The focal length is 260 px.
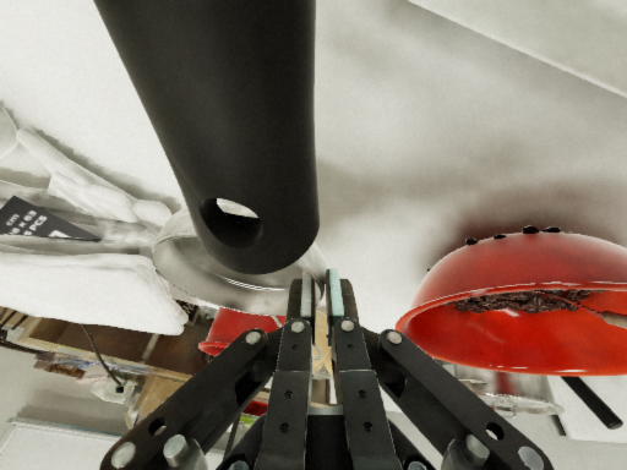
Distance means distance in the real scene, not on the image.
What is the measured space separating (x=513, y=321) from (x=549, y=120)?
182mm

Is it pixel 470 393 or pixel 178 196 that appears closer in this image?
pixel 470 393

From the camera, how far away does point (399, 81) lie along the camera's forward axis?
0.361 feet

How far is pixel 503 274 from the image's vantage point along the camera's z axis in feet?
0.43

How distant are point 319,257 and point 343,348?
4.9 cm

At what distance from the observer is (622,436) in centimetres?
57.5

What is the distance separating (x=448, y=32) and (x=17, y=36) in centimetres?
18.9

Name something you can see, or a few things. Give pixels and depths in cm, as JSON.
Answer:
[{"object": "white folded napkins", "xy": [18, 209], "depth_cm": 18.3}, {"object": "black frying pan", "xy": [256, 120], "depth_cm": 3.5}, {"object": "folded towels", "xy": [127, 301], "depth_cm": 23.6}]

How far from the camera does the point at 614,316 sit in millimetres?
144

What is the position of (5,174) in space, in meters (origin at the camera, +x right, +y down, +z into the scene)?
(-0.255, -0.050, 0.219)

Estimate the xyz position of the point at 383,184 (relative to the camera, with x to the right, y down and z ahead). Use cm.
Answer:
(4.1, -3.0, 15.6)

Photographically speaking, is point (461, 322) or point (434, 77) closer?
point (434, 77)

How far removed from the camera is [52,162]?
0.17 metres

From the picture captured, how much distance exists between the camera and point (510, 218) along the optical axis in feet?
0.53

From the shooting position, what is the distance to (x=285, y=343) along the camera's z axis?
106 millimetres

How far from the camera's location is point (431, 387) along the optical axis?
0.09m

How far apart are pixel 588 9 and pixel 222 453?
1534 millimetres

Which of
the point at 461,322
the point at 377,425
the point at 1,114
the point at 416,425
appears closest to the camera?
the point at 377,425
